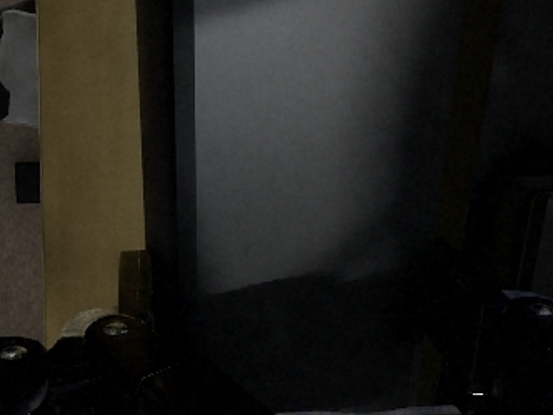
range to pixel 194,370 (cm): 9.8
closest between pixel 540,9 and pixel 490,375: pixel 490,375
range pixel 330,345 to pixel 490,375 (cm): 3.4
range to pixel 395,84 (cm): 14.0
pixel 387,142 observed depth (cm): 14.4
